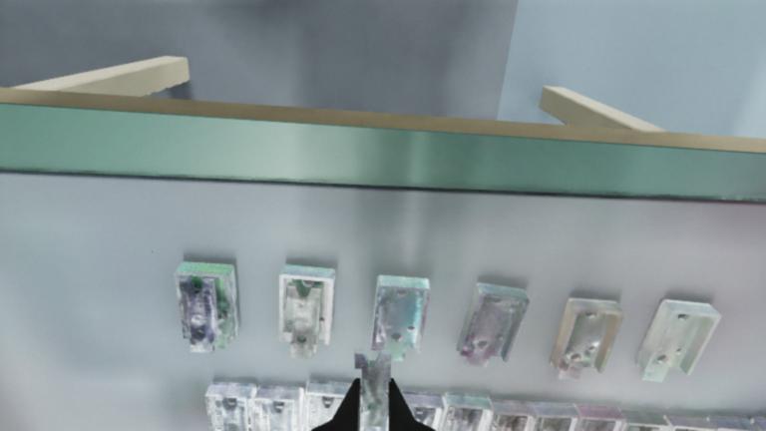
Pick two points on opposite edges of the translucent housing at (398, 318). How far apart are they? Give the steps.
Real span ≈ 1.9 cm
Edge pixels: (374, 316), (425, 321)
Span in the image = √((425 - 374)² + (321 - 316)²) = 51 px
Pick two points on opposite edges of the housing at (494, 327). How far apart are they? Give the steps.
Real span ≈ 2.0 cm
Edge pixels: (464, 318), (517, 334)
Span in the image = √((517 - 464)² + (334 - 318)²) = 55 px
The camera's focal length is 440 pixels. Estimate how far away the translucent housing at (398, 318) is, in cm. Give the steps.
Depth = focal length × real span / span in the image = 440 × 1.9 / 51 = 16.4 cm
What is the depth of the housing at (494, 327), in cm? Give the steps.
Depth = focal length × real span / span in the image = 440 × 2.0 / 55 = 16.0 cm
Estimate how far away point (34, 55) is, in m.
0.793
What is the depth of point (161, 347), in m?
0.176
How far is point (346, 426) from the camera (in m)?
0.118
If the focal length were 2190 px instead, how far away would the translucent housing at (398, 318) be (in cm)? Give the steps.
Depth = focal length × real span / span in the image = 2190 × 1.9 / 51 = 81.6 cm
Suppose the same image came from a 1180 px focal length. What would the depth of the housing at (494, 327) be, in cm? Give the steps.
Depth = focal length × real span / span in the image = 1180 × 2.0 / 55 = 42.9 cm
